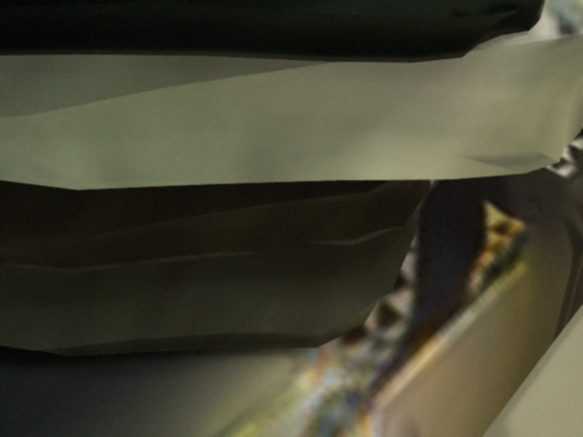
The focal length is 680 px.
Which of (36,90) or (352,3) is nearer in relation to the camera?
(352,3)

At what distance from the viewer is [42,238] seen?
0.604 feet

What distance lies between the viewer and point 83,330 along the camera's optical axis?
21.4cm

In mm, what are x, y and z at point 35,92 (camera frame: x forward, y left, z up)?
(148, 55, 27)

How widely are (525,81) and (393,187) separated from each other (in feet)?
0.203

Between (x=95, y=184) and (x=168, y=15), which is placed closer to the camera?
(x=168, y=15)

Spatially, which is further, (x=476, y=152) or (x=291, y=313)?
(x=291, y=313)

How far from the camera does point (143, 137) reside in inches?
6.04

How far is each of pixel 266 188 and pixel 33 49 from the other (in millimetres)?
77

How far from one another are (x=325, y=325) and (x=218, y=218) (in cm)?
5.0

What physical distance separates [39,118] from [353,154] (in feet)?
0.228

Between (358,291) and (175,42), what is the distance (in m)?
0.118

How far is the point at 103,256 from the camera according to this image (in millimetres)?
195

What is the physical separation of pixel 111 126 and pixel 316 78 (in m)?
0.046

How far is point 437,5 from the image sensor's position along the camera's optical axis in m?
0.105

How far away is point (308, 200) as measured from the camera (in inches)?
7.32

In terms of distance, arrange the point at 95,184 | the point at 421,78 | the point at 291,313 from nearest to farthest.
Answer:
the point at 421,78 → the point at 95,184 → the point at 291,313

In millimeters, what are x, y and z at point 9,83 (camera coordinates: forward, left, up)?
(155, 64, 31)

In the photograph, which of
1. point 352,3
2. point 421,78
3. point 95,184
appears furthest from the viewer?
point 95,184

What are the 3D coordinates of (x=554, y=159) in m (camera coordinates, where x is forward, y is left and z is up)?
(0.166, -0.064, 0.014)

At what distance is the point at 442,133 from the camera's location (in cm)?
15.4

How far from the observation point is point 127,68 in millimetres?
148

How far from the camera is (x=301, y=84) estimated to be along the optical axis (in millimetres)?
141
